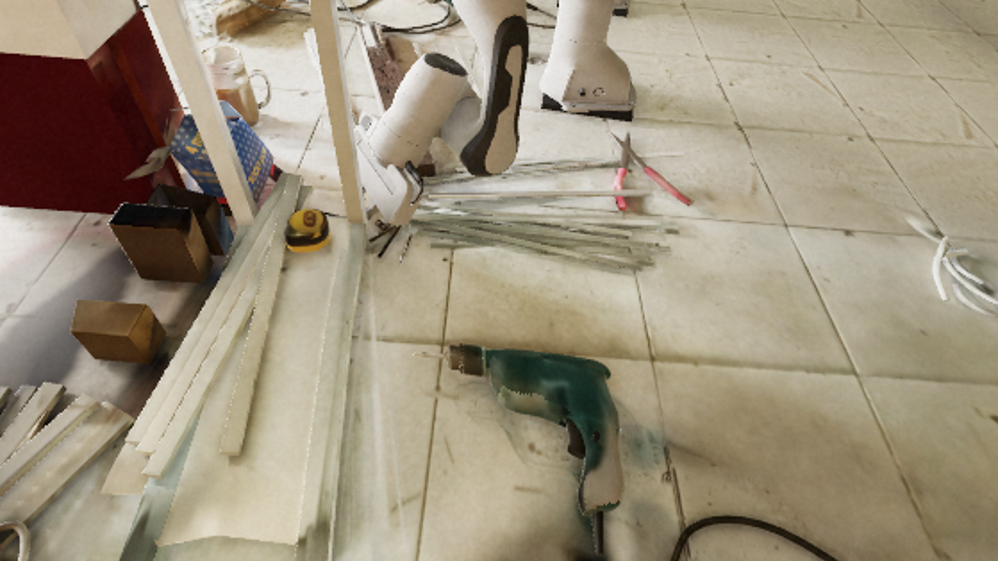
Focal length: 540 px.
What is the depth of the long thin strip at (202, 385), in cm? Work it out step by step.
True span ≈ 27.8 cm
Edge pixels: (151, 477), (262, 278)
Apparent span = √((262 - 151)² + (477 - 278)²) = 228 px
Depth = focal length × true span / apparent span = 540 × 27.8 / 228 = 65.8 cm
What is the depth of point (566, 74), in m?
1.152
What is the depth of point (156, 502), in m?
0.586
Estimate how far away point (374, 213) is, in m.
0.919
